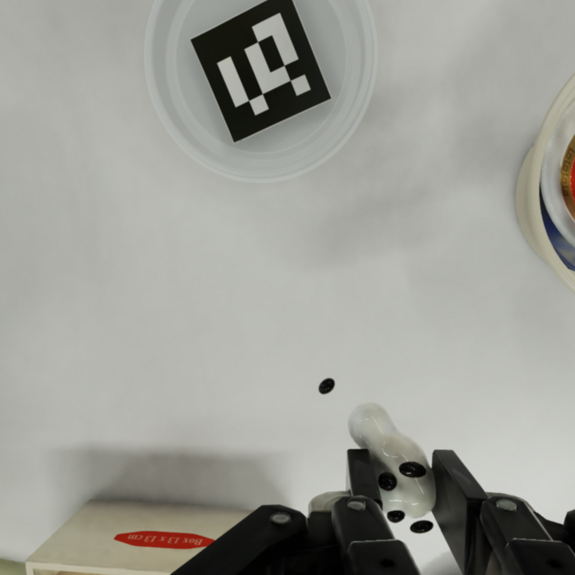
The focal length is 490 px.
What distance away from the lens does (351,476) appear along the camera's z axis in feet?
0.451

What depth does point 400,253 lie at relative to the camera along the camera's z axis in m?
0.267

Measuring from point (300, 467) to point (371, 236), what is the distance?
0.471ft

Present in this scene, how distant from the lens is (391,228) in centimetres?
26.7

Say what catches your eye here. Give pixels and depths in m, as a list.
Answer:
- round tub lid [304,98]: 0.263 m

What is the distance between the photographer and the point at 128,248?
0.294 metres

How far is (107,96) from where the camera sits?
0.286 meters

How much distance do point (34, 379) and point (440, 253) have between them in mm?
256

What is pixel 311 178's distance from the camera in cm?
27.2

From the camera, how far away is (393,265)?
26.9 centimetres

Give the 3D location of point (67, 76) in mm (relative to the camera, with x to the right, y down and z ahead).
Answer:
(-118, -113, 289)

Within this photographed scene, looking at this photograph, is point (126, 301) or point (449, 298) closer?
point (449, 298)

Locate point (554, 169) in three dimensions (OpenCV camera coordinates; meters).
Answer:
(0.111, -0.049, 0.201)

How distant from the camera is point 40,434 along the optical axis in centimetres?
31.7

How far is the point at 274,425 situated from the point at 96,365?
0.114 meters

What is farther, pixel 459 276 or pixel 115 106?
pixel 115 106

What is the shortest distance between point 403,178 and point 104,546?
10.11 inches

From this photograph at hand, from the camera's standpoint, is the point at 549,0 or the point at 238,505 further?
the point at 238,505
